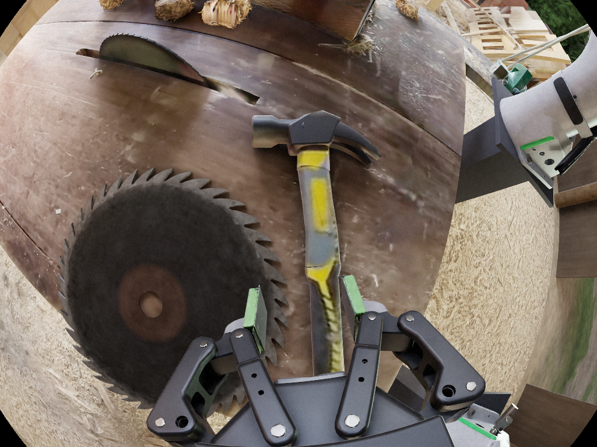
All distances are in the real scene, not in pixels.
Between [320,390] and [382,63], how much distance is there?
0.391 m

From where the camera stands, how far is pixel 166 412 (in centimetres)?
6.8

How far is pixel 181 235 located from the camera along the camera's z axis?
0.704ft

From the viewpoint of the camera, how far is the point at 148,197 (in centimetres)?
21.3

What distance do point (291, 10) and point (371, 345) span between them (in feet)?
1.381

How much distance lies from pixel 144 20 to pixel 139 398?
54.1 cm

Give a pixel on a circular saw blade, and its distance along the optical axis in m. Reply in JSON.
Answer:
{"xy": [106, 252], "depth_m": 0.197}

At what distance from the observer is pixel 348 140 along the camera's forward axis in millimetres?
231

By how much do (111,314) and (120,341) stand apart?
0.031 m

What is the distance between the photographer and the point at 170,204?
0.710 feet

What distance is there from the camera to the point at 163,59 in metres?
0.215

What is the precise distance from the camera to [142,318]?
0.196 metres

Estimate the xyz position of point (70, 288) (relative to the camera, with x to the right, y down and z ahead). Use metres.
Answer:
(-0.259, 0.074, 0.182)

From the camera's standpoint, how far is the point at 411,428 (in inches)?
1.14

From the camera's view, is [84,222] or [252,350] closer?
[252,350]

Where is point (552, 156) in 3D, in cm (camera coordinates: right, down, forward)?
(47.7, -12.6, 26.2)

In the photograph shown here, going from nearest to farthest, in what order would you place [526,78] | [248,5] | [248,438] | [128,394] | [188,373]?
[248,438], [188,373], [128,394], [248,5], [526,78]

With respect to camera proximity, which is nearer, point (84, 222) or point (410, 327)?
point (410, 327)
